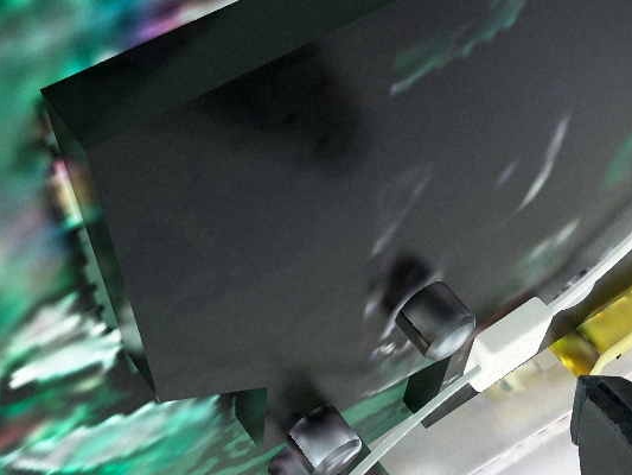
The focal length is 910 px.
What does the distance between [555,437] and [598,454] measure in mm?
72

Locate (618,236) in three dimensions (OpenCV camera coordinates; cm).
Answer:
(3.7, 0.0, 11.2)

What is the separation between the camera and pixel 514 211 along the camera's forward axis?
3.33 inches

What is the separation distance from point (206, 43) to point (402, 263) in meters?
0.034

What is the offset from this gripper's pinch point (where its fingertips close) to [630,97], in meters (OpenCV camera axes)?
(0.032, -0.027, 0.003)

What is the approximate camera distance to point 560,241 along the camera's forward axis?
99 millimetres

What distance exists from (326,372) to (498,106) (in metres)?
0.031

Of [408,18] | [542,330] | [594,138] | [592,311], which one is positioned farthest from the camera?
[592,311]

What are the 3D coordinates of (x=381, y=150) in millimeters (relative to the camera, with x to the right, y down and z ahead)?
(4, -6, 62)

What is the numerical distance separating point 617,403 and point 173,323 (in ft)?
0.112

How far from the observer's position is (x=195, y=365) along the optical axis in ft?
0.221

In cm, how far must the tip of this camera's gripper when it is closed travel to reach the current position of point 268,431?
0.8

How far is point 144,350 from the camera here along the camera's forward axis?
62 millimetres

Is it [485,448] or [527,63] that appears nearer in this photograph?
[527,63]

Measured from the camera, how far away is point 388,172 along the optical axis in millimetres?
65

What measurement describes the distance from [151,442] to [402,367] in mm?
28

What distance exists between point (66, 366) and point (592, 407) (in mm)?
41

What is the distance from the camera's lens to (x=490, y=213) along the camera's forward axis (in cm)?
8.1

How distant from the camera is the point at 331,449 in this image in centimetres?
8.7

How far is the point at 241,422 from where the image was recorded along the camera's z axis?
9.1cm

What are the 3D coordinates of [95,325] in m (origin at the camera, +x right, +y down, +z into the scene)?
(-0.016, 0.006, 0.065)

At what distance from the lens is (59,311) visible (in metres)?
0.061

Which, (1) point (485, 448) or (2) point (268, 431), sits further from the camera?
(1) point (485, 448)

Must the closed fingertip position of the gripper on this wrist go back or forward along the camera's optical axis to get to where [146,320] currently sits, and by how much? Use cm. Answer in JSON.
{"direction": "back", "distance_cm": 2.1}

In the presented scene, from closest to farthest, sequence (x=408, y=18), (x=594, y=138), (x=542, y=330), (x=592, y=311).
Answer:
(x=408, y=18), (x=594, y=138), (x=542, y=330), (x=592, y=311)

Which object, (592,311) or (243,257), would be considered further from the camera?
(592,311)
